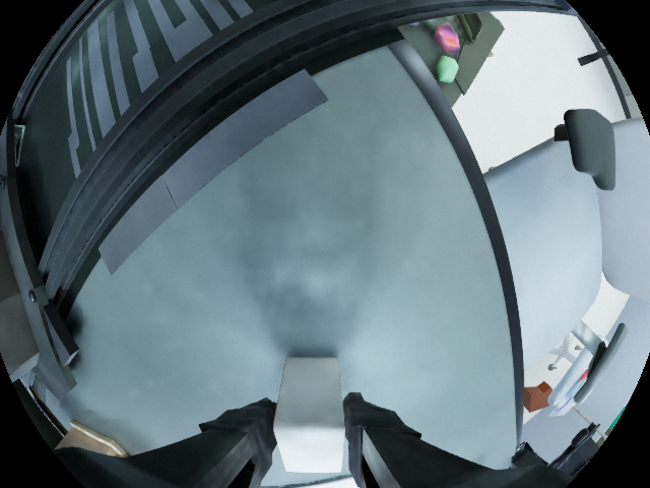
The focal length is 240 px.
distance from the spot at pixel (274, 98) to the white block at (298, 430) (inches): 4
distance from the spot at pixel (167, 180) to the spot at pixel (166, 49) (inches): 3
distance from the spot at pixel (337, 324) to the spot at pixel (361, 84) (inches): 4
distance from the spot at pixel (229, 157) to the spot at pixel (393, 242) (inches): 3
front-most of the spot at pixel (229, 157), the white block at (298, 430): white block at (298, 430)
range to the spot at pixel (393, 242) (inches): 3
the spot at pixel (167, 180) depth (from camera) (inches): 3
